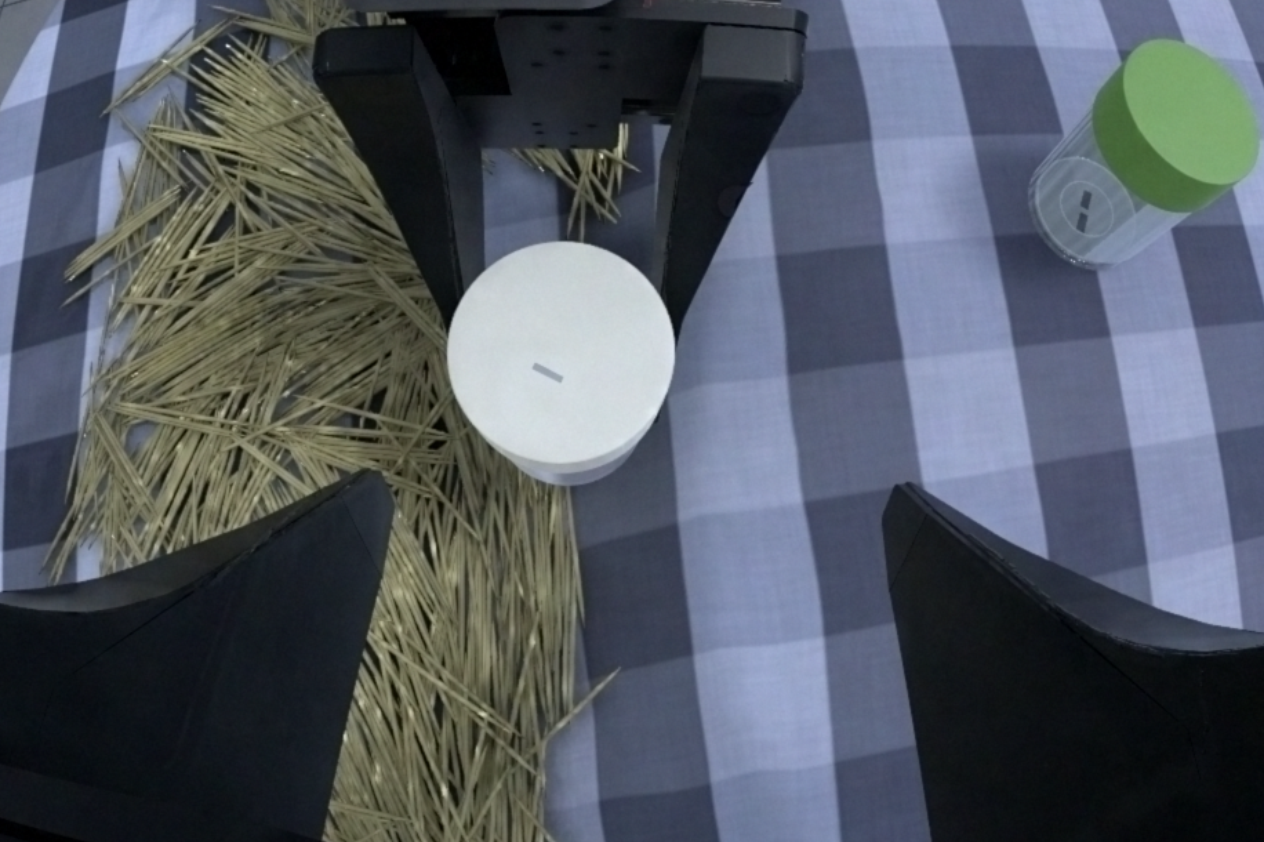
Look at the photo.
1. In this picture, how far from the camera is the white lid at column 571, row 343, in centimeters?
Roughly 19.5 centimeters.
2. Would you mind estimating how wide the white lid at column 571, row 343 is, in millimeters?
Roughly 50 millimeters.
